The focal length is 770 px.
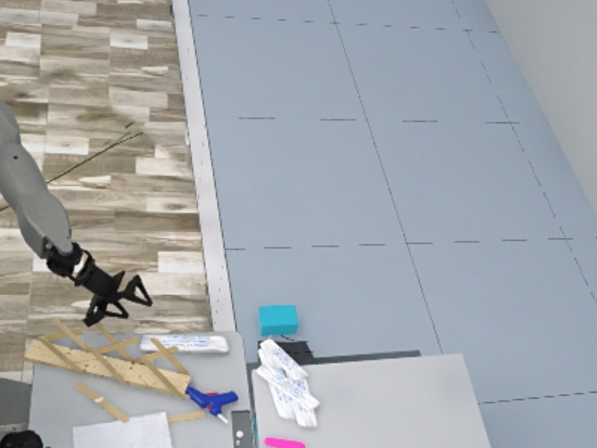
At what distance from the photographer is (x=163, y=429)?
181.3 cm

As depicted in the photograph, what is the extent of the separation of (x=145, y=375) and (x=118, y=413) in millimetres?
109

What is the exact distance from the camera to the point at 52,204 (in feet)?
5.970

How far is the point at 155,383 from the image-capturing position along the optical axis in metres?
1.874

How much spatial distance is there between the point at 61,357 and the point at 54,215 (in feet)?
1.102

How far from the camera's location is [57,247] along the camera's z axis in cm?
175.7

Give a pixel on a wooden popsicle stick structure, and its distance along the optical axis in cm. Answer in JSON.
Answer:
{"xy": [61, 357], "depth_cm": 184.1}

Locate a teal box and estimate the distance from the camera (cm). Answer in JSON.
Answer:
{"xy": [274, 322], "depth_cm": 218.7}

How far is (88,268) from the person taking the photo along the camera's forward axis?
1.809 m

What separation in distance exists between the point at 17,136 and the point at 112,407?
2.248 ft

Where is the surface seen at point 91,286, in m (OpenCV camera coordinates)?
(-0.474, 0.145, 1.807)

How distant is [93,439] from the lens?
177.5 cm

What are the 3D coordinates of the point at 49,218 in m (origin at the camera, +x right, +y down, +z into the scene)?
(-0.560, -0.011, 1.794)

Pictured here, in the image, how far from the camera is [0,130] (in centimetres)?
189.7

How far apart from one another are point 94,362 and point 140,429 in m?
0.210

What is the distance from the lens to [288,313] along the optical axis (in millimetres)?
2214
